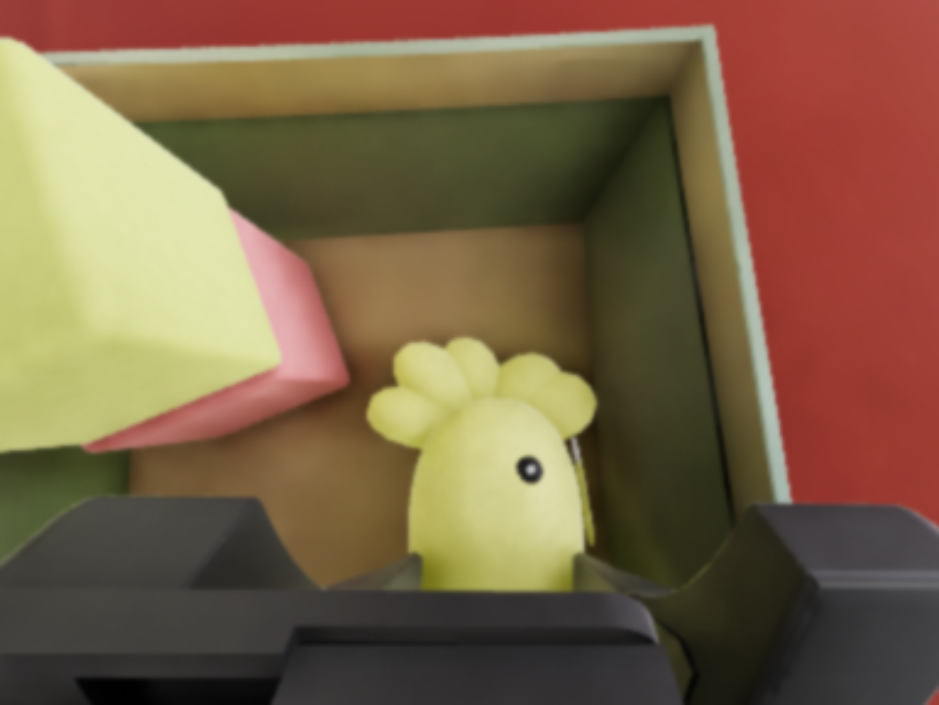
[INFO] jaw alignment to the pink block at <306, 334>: left by 6.9 centimeters and up by 6.5 centimeters
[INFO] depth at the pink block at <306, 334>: 15.9 centimeters
